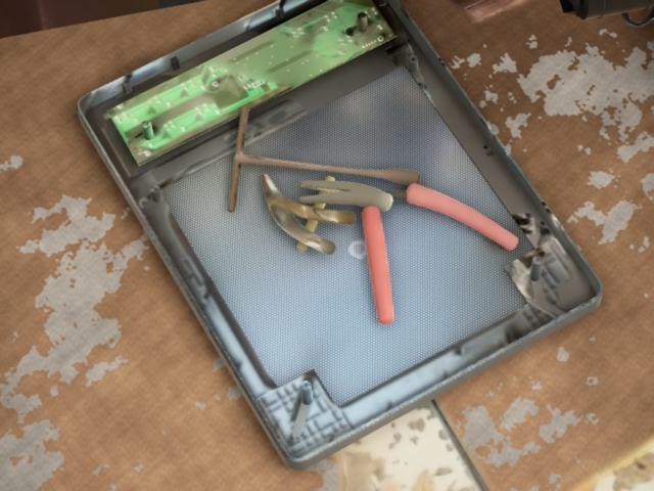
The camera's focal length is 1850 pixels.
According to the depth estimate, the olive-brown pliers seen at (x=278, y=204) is one hundred forty-two centimetres from the camera.
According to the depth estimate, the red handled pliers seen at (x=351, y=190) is one hundred forty-two centimetres from the camera.
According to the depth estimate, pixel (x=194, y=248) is one hundred forty-two centimetres from the camera.
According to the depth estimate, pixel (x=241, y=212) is one hundred forty-four centimetres from the camera.
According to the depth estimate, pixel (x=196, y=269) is one hundred forty-one centimetres from the camera.
